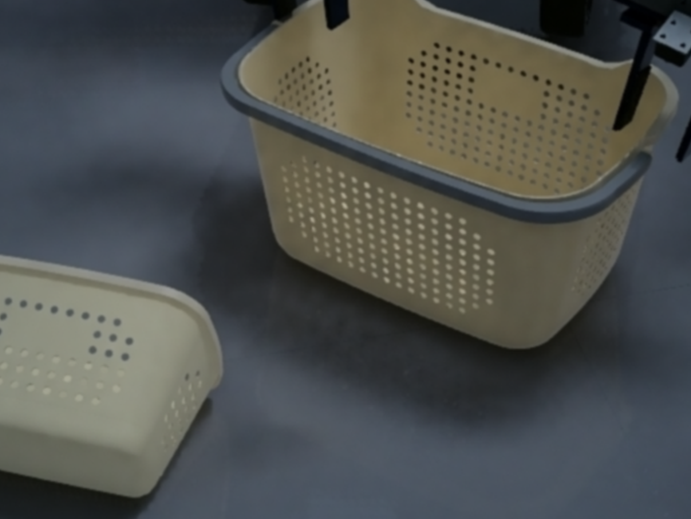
Q: How far does the camera sit from the surface at (393, 175)? No need to be exact. Answer in a sentence.
A: The surface at (393, 175) sits about 1.2 m away.
Q: I need to know which of the surface at (551, 266) and the surface at (322, 79) is farther from the camera. Answer in a sentence.
A: The surface at (322, 79) is farther.
Q: How far from the camera would you say the medium cream basket at (411, 207) is? No need to be exact. Tell me briefly.
A: Around 1.3 m.
Q: Distance of the surface at (601, 187) from the lens? No need to be exact. Tell me briefly.
A: Somewhere near 1.2 m.
Q: nearer the camera? the surface at (210, 162) or the surface at (485, 334)
Answer in a sentence.
A: The surface at (485, 334) is the nearer one.
Q: Give me the depth of the surface at (393, 291). No need to be exact. Tell me briefly.
A: 1.3 m or so.
